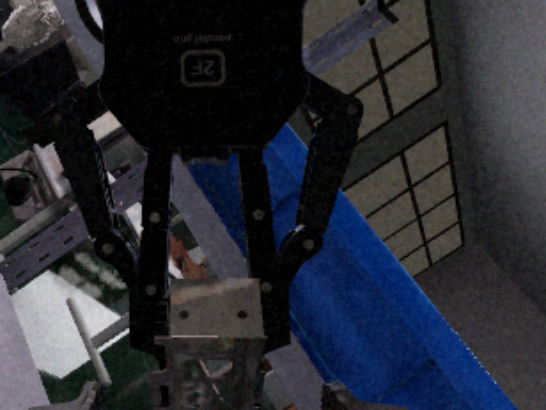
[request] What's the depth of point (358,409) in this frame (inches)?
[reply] roughly 6.2 in
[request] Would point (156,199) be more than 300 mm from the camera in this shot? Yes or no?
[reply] no
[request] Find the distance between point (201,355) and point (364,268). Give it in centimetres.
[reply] roughly 16.2 cm
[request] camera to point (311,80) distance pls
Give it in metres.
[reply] roughly 0.234 m
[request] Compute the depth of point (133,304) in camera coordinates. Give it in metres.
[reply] roughly 0.219 m
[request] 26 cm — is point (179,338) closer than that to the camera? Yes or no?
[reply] yes
